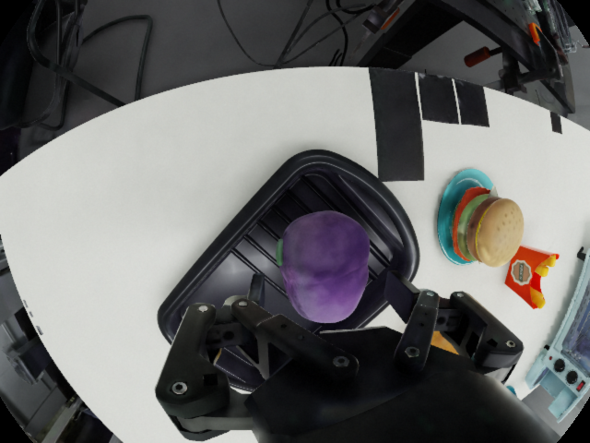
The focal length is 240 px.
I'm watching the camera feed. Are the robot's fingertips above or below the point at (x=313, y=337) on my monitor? above
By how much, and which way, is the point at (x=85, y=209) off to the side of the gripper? 25.0 cm to the left
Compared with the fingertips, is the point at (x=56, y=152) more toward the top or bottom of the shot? top
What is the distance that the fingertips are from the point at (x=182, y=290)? 11.8 cm
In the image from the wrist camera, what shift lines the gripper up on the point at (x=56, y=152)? 30.3 cm to the left, 12.0 cm up
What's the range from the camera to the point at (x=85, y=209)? 18.8 cm
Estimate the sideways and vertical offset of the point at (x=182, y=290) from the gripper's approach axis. 11.5 cm to the left, 1.9 cm down
